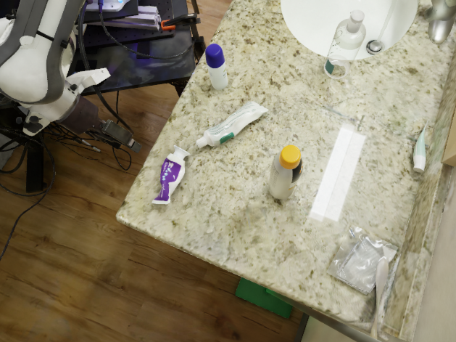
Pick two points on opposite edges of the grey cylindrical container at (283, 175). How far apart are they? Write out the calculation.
True size: about 4.9 cm
Edges: (270, 172), (298, 180)
Size in pixels = sqrt((298 - 270)^2 + (180 - 172)^2) = 29 px
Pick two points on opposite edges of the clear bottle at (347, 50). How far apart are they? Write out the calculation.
True size: about 5.7 cm
Edges: (331, 45), (357, 54)
Size in pixels = sqrt((357 - 331)^2 + (54 - 45)^2) = 28 px
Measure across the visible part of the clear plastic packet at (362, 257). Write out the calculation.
True size: about 10.8 cm
Edges: (348, 285), (375, 235)
Size in pixels = sqrt((375 - 348)^2 + (285 - 235)^2) = 57 px
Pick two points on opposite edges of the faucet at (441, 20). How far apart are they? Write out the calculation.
True size: about 7.3 cm
Edges: (424, 13), (453, 25)
Size in pixels = sqrt((453 - 424)^2 + (25 - 13)^2) = 31 px
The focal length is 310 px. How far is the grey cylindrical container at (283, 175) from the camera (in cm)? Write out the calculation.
Depth = focal length * true size / size in pixels = 310 * 4.9 / 29 = 52.4 cm
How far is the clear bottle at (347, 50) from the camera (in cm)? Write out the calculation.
Depth = focal length * true size / size in pixels = 310 * 5.7 / 28 = 63.1 cm
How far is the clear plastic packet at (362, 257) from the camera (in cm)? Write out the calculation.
Depth = focal length * true size / size in pixels = 310 * 10.8 / 57 = 58.7 cm
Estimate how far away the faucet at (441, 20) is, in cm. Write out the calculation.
Depth = focal length * true size / size in pixels = 310 * 7.3 / 31 = 73.0 cm
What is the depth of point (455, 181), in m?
0.54
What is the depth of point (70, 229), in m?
1.44
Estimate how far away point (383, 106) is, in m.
0.69
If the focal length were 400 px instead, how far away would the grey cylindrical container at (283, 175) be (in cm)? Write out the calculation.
Depth = focal length * true size / size in pixels = 400 * 4.9 / 29 = 67.6 cm
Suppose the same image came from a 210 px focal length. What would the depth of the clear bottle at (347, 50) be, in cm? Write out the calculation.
Depth = focal length * true size / size in pixels = 210 * 5.7 / 28 = 42.8 cm
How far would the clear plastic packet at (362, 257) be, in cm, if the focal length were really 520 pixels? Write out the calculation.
Depth = focal length * true size / size in pixels = 520 * 10.8 / 57 = 98.5 cm
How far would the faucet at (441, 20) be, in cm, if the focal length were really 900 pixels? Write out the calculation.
Depth = focal length * true size / size in pixels = 900 * 7.3 / 31 = 211.9 cm
